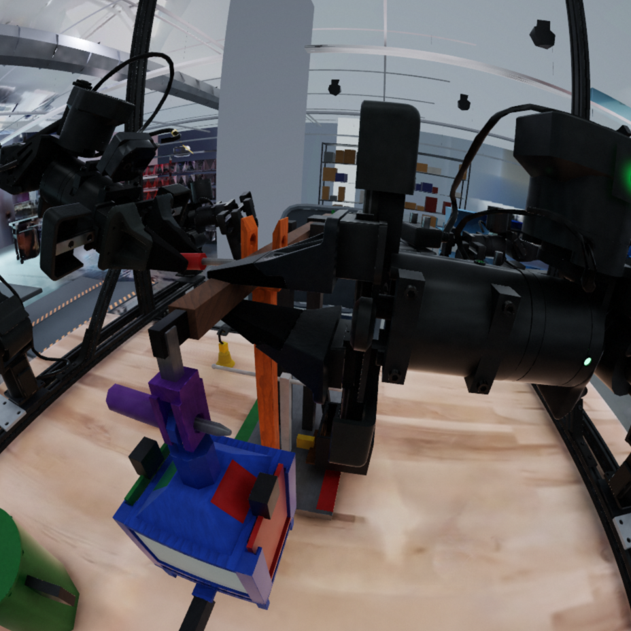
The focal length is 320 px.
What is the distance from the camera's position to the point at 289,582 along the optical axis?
0.222 m

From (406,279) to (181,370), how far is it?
0.095 meters

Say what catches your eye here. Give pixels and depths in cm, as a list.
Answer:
- red pane (268, 502): 13.3 cm
- stand (187, 405): 11.8 cm
- red pin (196, 259): 24.3 cm
- green cylindrical container (58, 566): 16.2 cm

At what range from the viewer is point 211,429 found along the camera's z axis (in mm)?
125

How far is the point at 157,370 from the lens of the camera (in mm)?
516

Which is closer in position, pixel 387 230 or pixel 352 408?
pixel 387 230

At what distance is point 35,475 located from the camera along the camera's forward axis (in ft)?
0.871

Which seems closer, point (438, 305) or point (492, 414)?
point (438, 305)

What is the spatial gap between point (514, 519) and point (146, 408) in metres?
0.397

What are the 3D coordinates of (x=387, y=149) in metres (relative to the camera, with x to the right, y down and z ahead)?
(0.025, -0.059, 0.100)

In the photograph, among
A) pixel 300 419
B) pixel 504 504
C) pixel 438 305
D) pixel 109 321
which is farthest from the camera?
pixel 109 321

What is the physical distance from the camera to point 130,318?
68.2 centimetres

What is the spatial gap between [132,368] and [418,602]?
0.560 metres

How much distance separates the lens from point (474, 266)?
12.9 centimetres

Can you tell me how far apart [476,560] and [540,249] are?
0.312 m

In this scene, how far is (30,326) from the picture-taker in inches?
13.55

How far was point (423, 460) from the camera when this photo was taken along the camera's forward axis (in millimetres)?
369

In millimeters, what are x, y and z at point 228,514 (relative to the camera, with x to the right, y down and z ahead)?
(-44, 99, 134)
